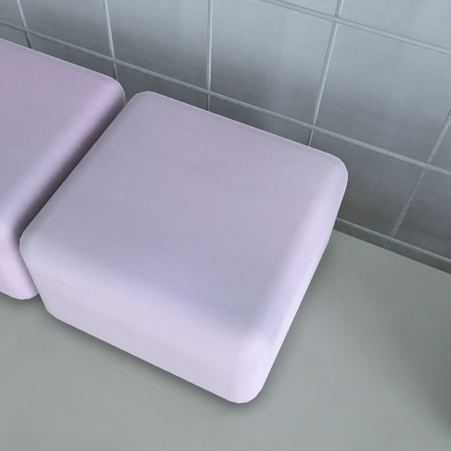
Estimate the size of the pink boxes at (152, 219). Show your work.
Real size ≈ 12.3 cm
Endpoints: (65, 179), (306, 289)
Size in pixels = √((306 − 65)² + (289 − 179)²) = 265 px
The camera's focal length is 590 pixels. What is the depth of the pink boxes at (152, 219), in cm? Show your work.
Depth = focal length × real size ÷ size in pixels = 590 × 12.3 ÷ 265 = 27.4 cm
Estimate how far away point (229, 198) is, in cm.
27.2
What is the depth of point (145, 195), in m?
0.273
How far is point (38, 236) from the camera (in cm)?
26.1
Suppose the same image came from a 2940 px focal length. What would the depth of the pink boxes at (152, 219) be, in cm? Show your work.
Depth = focal length × real size ÷ size in pixels = 2940 × 12.3 ÷ 265 = 136.5 cm
